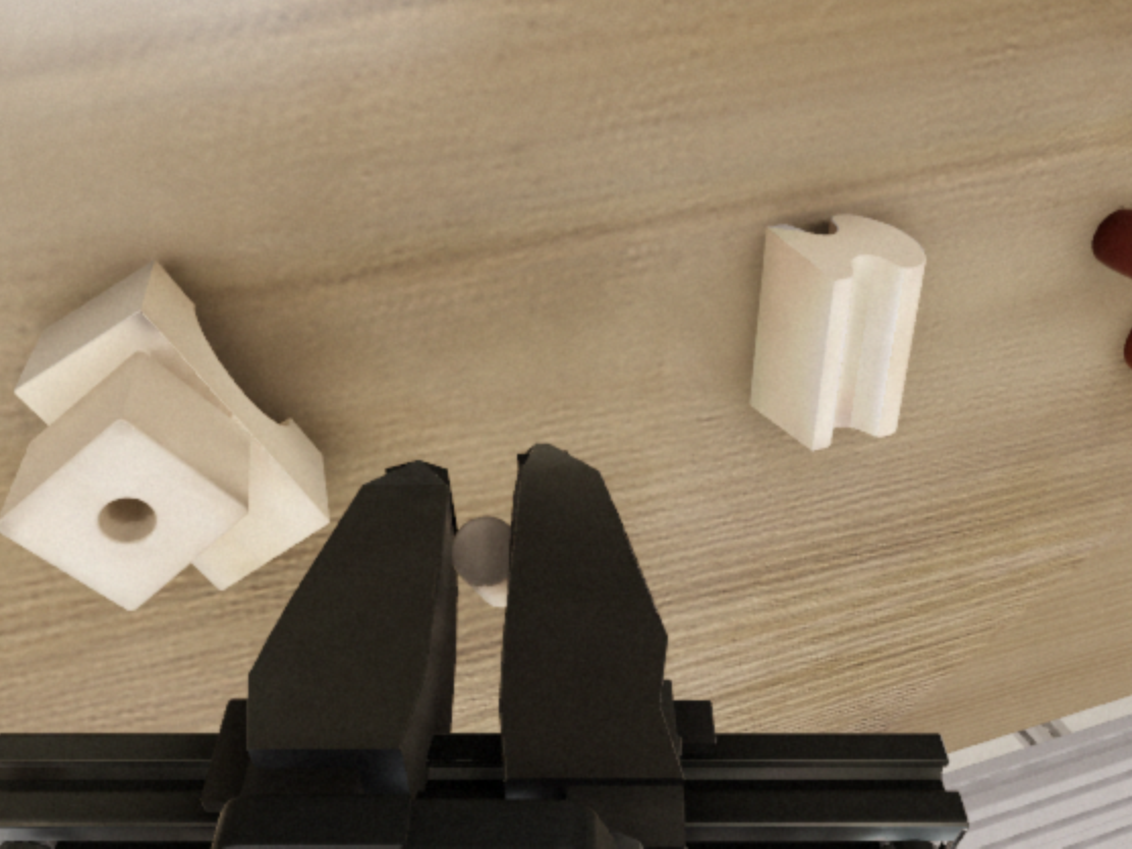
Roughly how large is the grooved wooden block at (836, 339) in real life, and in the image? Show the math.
Actual size ≈ 6.1 cm
Edge pixels: (826, 447), (848, 214)
Apparent size = √((848 - 826)² + (447 - 214)²) = 234 px
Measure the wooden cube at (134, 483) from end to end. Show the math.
Actual size ≈ 4.0 cm
Edge pixels: (67, 571), (201, 397)
Apparent size = √((201 - 67)² + (571 - 397)²) = 220 px
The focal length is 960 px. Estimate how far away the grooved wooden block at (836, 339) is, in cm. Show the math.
Distance = focal length · actual size / apparent size = 960 · 6.1 / 234 = 25.0 cm
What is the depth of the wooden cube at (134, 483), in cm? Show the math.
Distance = focal length · actual size / apparent size = 960 · 4.0 / 220 = 17.5 cm
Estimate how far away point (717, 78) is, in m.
0.228
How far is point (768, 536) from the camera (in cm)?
29.5
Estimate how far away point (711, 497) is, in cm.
28.2
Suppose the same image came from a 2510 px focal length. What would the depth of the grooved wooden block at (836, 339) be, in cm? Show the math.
Distance = focal length · actual size / apparent size = 2510 · 6.1 / 234 = 65.4 cm
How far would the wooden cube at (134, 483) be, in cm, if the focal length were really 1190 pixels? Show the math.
Distance = focal length · actual size / apparent size = 1190 · 4.0 / 220 = 21.6 cm
